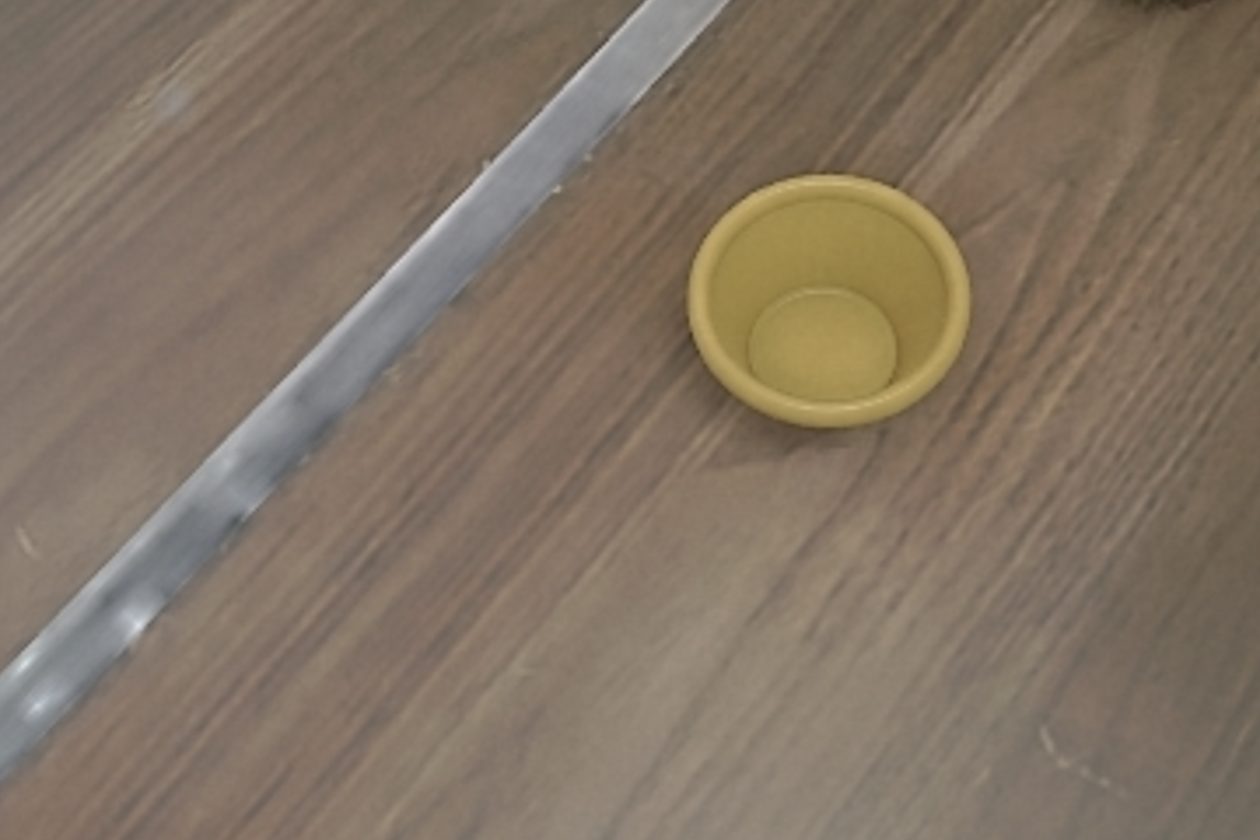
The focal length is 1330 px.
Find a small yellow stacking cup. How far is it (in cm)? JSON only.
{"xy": [778, 267], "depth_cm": 29.2}
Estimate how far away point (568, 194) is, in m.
0.319
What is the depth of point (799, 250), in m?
0.291
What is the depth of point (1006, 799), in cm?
25.3
